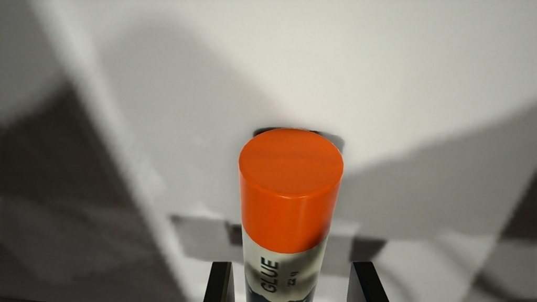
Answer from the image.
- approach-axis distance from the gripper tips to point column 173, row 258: 1 in
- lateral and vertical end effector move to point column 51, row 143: left by 3 in, then up by 2 in
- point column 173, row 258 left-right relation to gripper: left
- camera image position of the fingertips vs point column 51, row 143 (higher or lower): lower
